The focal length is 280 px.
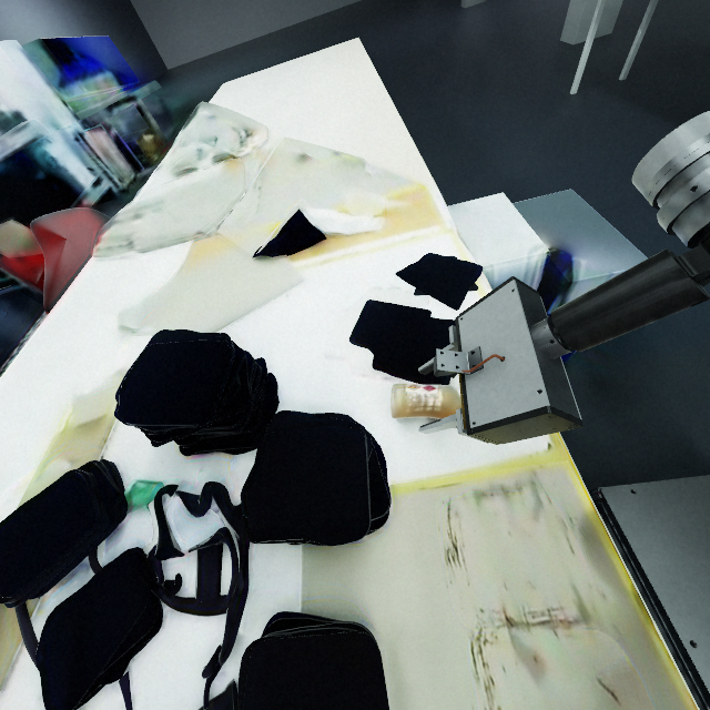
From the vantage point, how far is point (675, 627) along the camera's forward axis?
504mm

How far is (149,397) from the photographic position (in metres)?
0.355

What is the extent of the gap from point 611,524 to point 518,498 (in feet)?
1.639

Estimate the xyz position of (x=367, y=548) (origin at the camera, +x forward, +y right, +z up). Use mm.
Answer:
(346, 16, -236)

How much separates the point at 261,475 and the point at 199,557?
0.155 meters

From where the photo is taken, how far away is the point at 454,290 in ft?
1.778

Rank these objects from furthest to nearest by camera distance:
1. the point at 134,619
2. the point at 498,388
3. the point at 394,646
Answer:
the point at 134,619, the point at 394,646, the point at 498,388

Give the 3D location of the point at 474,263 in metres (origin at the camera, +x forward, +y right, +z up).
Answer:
(0.570, 0.240, 0.184)

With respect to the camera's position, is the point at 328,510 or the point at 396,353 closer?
the point at 328,510

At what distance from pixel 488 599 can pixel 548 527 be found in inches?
4.04

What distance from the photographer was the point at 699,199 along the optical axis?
17.1 cm

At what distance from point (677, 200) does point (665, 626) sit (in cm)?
78.7

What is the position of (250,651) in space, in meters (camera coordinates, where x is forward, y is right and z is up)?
(0.279, -0.103, -0.292)

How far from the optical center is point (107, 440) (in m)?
0.520

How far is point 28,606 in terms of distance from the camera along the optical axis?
1.272 ft

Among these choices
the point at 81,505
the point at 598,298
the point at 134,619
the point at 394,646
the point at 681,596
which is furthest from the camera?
the point at 681,596

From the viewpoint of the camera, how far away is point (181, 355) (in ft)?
1.265

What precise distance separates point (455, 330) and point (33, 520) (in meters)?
0.621

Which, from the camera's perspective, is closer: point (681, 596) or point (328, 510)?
point (328, 510)

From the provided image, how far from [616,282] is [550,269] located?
76.3cm

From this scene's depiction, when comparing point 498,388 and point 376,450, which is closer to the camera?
point 498,388

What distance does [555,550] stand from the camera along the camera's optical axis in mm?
308

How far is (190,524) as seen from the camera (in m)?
0.406
